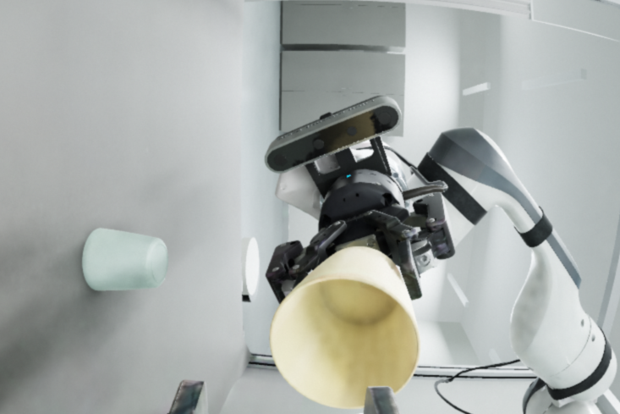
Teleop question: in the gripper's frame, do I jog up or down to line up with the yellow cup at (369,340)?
down

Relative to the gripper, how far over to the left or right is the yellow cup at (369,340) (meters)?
right by 0.051 m

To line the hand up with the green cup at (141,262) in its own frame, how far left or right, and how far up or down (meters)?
left by 0.160 m and down by 0.046 m

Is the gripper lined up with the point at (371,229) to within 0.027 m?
no

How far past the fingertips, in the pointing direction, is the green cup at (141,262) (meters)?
roughly 0.316 m

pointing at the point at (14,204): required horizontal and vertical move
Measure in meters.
left by 0.247 m and up by 0.036 m

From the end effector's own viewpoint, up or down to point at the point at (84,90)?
up

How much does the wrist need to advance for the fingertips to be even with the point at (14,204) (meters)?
roughly 0.220 m

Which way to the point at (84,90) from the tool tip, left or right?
left

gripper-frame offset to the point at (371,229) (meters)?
right by 0.059 m, up by 0.016 m and forward by 0.188 m

